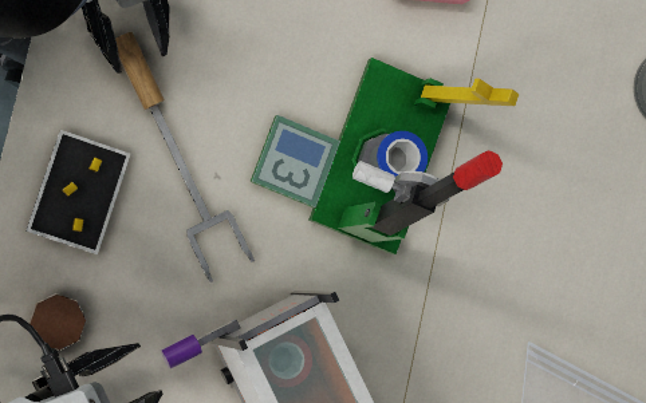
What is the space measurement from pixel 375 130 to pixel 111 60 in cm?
25.1

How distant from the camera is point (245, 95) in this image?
1.160 metres

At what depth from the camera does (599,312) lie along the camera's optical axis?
1.242 meters

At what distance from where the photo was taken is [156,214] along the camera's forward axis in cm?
113.0

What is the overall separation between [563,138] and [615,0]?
0.474 feet

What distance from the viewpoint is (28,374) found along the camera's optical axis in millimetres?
1091

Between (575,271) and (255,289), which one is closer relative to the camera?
(255,289)

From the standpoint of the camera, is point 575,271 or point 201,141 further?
point 575,271

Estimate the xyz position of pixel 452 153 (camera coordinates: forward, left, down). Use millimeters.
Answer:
(1211, -118, -44)

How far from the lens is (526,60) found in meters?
1.237

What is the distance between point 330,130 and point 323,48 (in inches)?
2.93

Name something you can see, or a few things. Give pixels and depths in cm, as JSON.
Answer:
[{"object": "press", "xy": [398, 105], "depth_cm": 118.6}]

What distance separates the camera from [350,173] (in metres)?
1.169

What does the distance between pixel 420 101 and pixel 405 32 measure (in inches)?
2.83

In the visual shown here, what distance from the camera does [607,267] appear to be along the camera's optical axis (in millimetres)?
1247

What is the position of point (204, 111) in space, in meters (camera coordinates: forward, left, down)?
(1.148, 0.105, -0.079)

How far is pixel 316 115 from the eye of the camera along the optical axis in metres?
1.177
